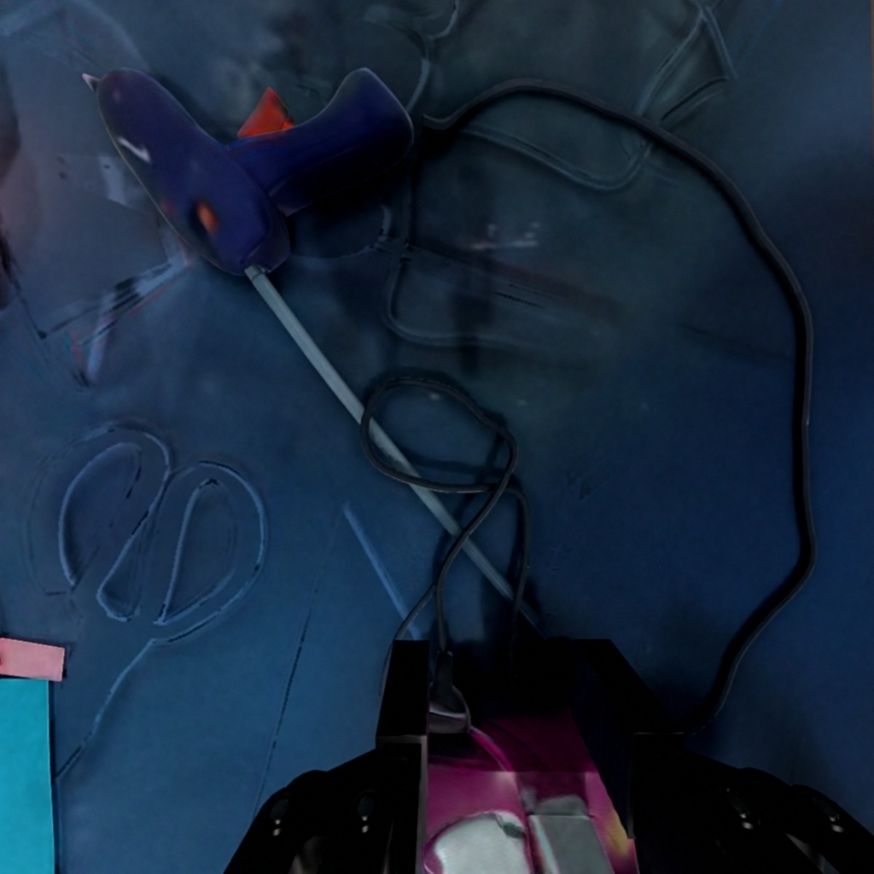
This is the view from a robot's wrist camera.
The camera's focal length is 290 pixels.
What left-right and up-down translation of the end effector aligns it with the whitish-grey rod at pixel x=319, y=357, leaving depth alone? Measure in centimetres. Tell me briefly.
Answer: Move 7.2 cm to the left and 8.7 cm up.
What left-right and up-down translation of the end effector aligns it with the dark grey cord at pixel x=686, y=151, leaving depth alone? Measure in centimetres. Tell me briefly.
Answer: Move 11.4 cm to the right and 19.4 cm up.
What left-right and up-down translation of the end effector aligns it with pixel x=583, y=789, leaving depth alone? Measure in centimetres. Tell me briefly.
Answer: Move 4.9 cm to the right and 10.3 cm down.
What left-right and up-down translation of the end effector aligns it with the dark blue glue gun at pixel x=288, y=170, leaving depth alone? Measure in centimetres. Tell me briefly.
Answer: Move 8.0 cm to the left and 16.8 cm up.
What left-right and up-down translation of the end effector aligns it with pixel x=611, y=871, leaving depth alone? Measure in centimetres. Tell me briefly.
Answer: Move 4.9 cm to the right and 10.7 cm down.
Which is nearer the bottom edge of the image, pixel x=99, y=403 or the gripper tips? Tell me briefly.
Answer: The gripper tips are nearer the bottom of the image than pixel x=99, y=403.
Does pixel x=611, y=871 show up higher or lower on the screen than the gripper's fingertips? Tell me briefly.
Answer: Pixel x=611, y=871 is lower in the picture.
